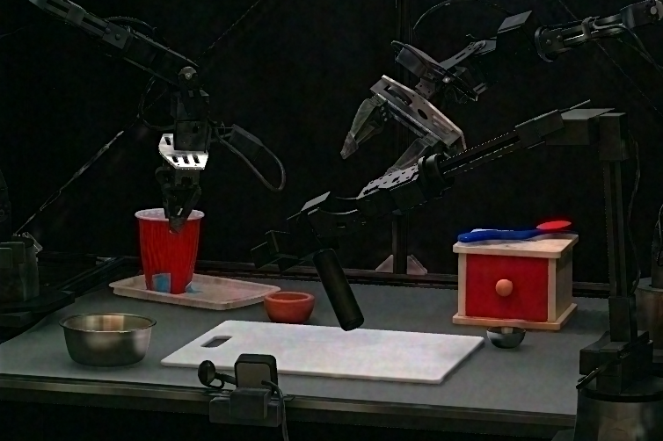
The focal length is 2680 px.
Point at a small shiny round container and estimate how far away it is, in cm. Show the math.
Position in the image: (513, 333)
Edges: (488, 337), (523, 337)
Size in pixels = 523 - 488 = 35 px
Physical size ≈ 4.7 cm
Distance from the camera = focal length · physical size / size in pixels = 2680 · 4.7 / 35 = 359.9 cm
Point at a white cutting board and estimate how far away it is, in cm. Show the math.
Position in the image: (367, 349)
Edges: (189, 342), (464, 361)
Size in pixels = √((464 - 189)² + (361 - 342)²) = 276 px
Physical size ≈ 36.4 cm
Distance from the camera = focal length · physical size / size in pixels = 2680 · 36.4 / 276 = 353.4 cm
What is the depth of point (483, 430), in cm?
315.0
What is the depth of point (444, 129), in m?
3.481
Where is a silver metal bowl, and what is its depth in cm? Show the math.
Position in the image: (122, 346)
Edges: (65, 339), (149, 339)
Size in pixels = 149 - 65 = 84 px
Physical size ≈ 10.5 cm
Distance from the camera = focal length · physical size / size in pixels = 2680 · 10.5 / 84 = 335.0 cm
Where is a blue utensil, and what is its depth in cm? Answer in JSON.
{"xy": [469, 238], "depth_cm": 364.4}
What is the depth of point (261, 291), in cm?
383.3
